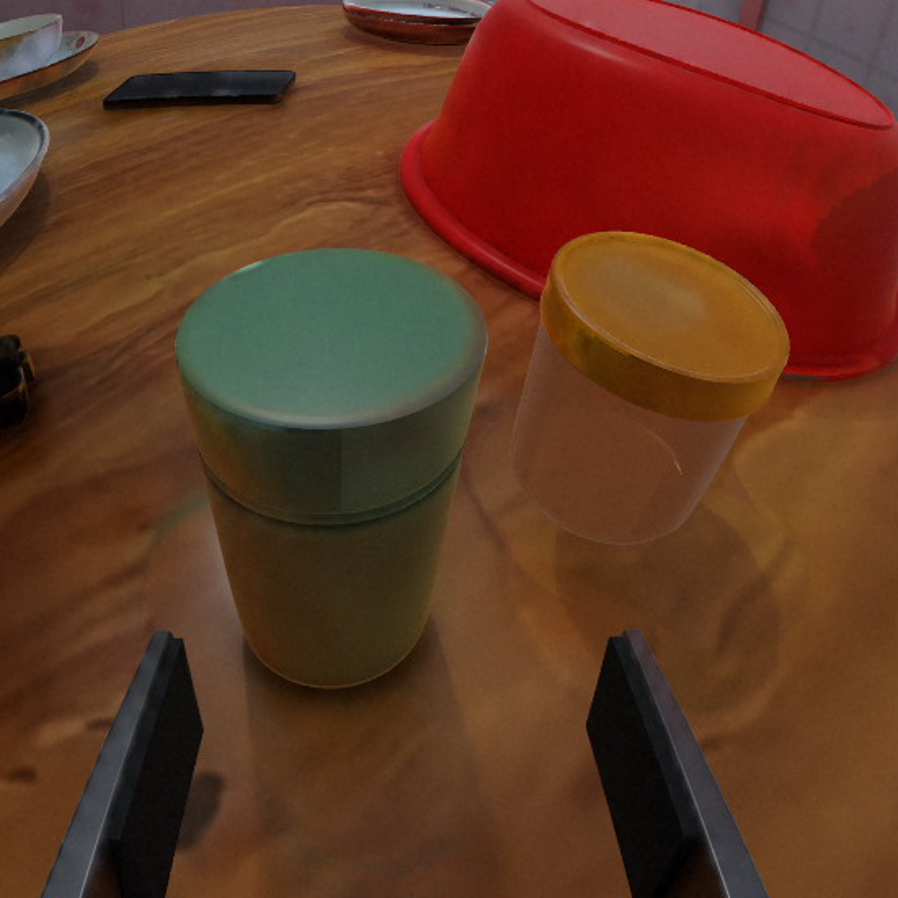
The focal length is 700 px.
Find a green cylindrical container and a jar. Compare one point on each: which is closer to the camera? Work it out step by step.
Green cylindrical container: pixel (319, 575), depth: about 16.1 cm
Jar: pixel (624, 469), depth: about 22.2 cm
Depths: 16.1 < 22.2
Closer: green cylindrical container
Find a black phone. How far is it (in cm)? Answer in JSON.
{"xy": [142, 85], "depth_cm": 54.4}
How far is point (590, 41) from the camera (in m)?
0.293
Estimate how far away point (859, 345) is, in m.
0.342
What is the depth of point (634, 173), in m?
0.301
